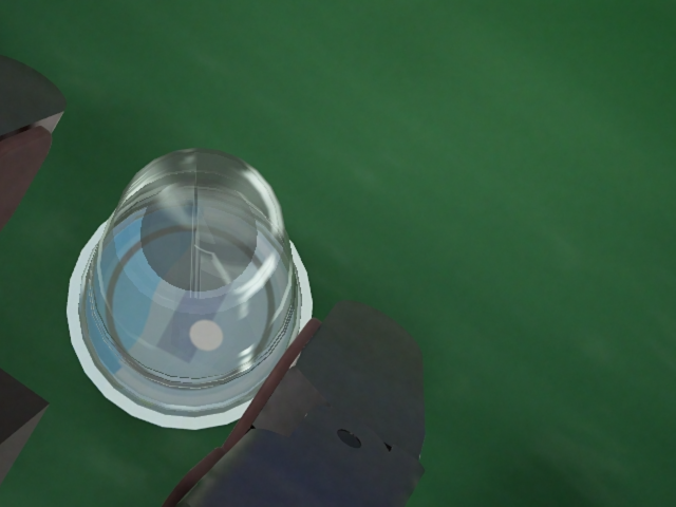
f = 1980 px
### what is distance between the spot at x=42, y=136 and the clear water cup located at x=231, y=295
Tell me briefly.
About 5.6 cm apart.

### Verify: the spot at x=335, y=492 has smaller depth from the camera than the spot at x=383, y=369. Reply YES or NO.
YES

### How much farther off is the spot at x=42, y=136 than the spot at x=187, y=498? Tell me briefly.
Estimated 8.5 cm.

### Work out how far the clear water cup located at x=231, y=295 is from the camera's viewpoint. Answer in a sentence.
It's 42.2 cm away.

